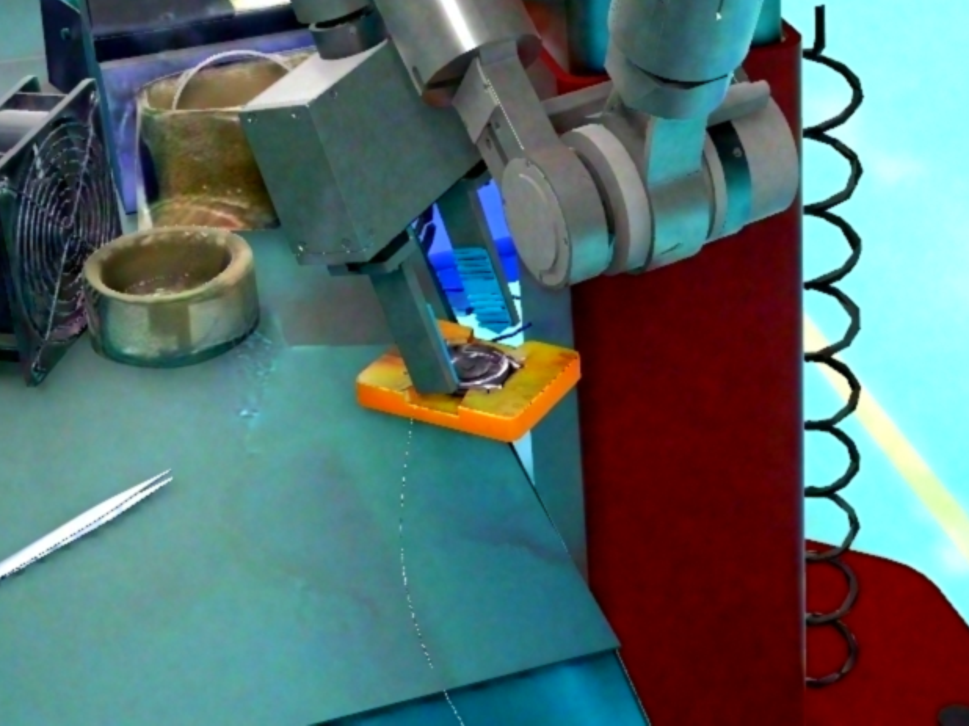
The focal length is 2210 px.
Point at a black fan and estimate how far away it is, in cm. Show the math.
Position in the image: (63, 215)
Edge pixels: (4, 95), (50, 372)
Size in the image = sqrt((50 - 4)^2 + (372 - 95)^2) = 281 px
Actual size ≈ 15.2 cm
Depth = focal length * actual size / size in the image = 2210 * 15.2 / 281 = 119.5 cm
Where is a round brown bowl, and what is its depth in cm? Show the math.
Position in the image: (140, 319)
Edge pixels: (86, 307), (256, 286)
Size in the image = sqrt((256 - 86)^2 + (307 - 286)^2) = 171 px
Actual size ≈ 9.2 cm
Depth = focal length * actual size / size in the image = 2210 * 9.2 / 171 = 118.9 cm
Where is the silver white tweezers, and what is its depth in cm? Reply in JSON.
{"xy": [38, 551], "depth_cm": 103.3}
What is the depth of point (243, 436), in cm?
112.2
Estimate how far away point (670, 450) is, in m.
1.27
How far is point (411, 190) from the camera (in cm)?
107.1
